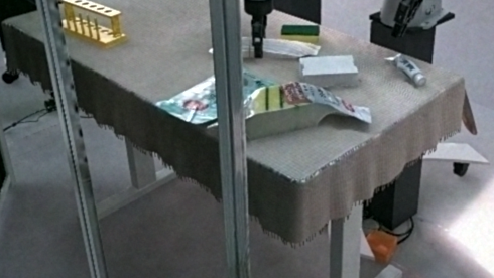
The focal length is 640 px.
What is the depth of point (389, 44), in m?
1.89
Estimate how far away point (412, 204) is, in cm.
220.7
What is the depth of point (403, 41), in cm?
184.9
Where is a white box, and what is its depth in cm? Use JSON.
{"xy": [323, 73], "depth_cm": 151.6}
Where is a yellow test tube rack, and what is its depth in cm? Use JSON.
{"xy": [91, 31], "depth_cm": 173.2}
